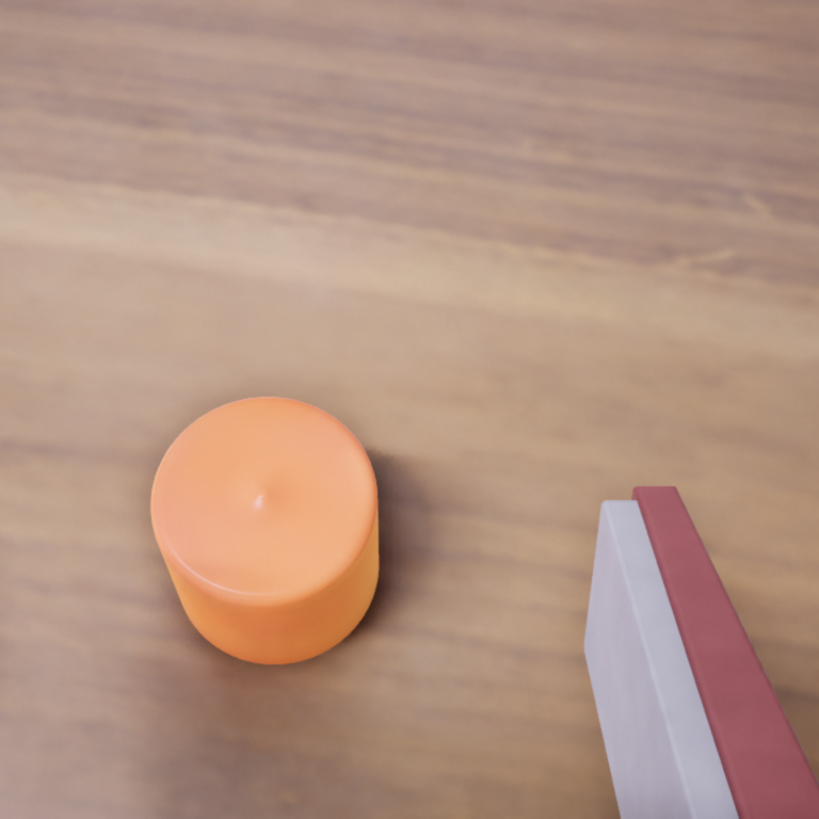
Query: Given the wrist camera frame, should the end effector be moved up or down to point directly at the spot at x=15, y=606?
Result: down
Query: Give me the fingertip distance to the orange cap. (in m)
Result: 0.026 metres
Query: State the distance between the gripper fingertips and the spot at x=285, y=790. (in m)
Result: 0.049 metres
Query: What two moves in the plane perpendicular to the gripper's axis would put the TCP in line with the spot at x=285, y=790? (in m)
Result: 0.003 metres to the left / 0.046 metres down
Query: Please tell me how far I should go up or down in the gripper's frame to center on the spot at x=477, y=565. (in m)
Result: 0.031 metres down
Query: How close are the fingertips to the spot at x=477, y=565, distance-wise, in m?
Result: 0.055 metres
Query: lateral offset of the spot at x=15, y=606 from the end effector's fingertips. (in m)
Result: 0.039 metres to the left
